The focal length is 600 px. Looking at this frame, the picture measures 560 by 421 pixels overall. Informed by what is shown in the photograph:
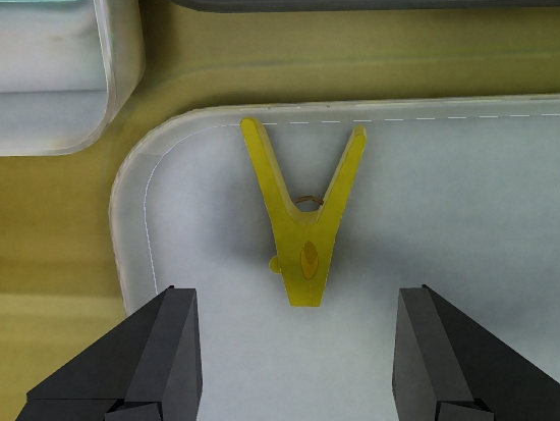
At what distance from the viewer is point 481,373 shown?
0.103m

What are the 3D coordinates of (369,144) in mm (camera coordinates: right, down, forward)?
(25, -19, 168)

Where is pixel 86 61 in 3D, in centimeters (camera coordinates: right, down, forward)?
(-5.4, -4.2, 16.9)

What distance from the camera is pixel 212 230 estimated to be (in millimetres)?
184

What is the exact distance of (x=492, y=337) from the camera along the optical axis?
113 millimetres

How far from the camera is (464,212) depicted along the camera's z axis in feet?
0.567

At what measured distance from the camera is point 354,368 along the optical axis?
0.650 feet

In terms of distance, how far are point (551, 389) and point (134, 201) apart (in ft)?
0.400

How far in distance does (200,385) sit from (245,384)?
0.072 m

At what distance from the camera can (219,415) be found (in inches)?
8.35

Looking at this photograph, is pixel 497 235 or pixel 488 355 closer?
pixel 488 355

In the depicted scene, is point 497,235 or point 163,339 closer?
point 163,339

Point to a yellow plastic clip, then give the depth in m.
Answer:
(306, 280), 0.176 m

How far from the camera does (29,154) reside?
0.140 meters

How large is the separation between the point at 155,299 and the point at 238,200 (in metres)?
0.058

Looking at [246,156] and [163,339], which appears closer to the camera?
[163,339]

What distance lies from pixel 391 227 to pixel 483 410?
0.282ft

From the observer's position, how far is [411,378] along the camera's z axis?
11.6 centimetres
